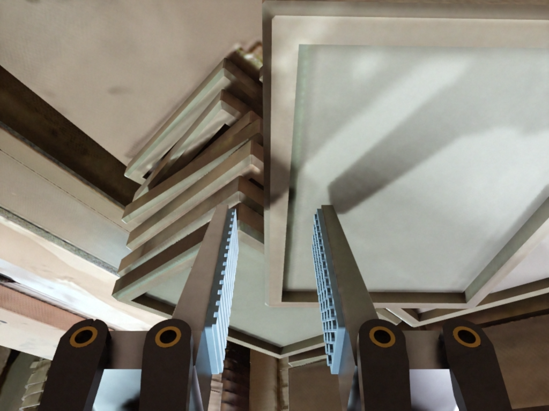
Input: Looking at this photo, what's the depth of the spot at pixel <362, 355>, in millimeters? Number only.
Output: 83
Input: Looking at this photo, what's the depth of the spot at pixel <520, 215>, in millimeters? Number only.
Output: 166
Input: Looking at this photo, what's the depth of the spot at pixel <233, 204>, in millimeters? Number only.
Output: 199
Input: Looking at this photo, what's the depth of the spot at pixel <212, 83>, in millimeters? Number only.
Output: 230
